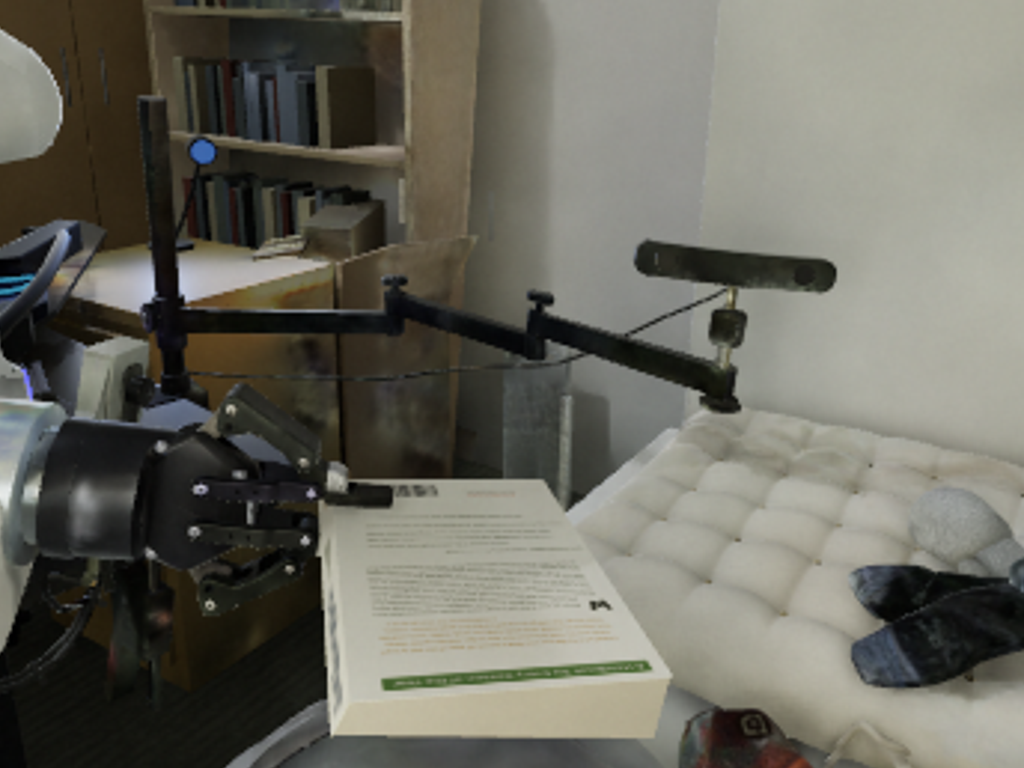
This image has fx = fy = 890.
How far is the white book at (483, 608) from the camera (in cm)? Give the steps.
True size ≈ 14.3 cm
Endpoints: (325, 608), (628, 608)
Apparent size = 628 − 325 = 303 px
Depth = focal length × true size / apparent size = 890 × 14.3 / 303 = 42.0 cm
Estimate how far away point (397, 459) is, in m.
2.075
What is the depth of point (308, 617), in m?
1.875
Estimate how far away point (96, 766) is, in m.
1.474
